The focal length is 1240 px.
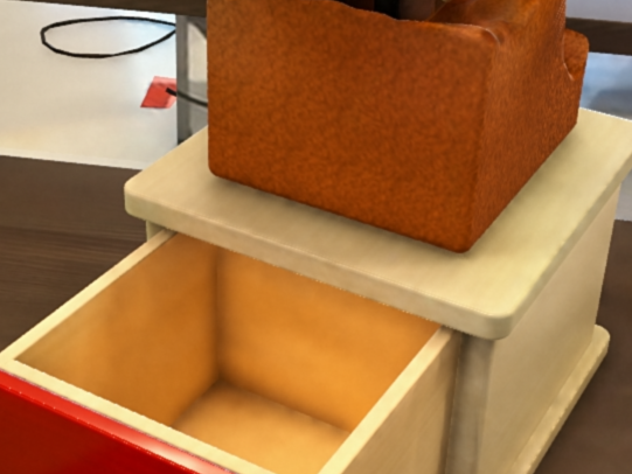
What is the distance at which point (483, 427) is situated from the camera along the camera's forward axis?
414 mm

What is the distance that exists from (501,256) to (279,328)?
10.1cm

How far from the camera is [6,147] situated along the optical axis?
2.11m

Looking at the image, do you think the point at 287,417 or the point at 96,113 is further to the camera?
the point at 96,113

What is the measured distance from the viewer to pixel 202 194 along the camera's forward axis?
43.4 centimetres

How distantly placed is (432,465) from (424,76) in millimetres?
130

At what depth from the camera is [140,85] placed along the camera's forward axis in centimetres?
233.0

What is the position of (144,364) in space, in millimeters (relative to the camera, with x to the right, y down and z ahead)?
(-61, 46, 444)

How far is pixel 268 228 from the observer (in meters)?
0.42

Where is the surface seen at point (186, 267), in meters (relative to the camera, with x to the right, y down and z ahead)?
(-0.047, 0.011, 0.450)

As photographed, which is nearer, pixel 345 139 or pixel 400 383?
pixel 400 383

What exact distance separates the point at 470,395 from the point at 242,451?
10.1 cm

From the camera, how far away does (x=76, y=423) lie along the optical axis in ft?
1.15

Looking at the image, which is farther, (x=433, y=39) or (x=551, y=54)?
(x=551, y=54)

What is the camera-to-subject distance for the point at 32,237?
0.61m

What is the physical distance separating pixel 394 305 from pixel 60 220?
0.28 m

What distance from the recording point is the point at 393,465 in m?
0.38

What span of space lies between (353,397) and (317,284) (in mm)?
48

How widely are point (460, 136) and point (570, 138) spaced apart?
0.361 ft

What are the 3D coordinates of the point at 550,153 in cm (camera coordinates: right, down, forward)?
(8.7, -3.1, 45.8)

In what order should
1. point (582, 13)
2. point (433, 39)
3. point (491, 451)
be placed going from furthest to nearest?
1. point (582, 13)
2. point (491, 451)
3. point (433, 39)

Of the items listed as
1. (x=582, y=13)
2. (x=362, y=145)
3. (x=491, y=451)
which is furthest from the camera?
(x=582, y=13)

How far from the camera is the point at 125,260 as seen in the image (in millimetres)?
420
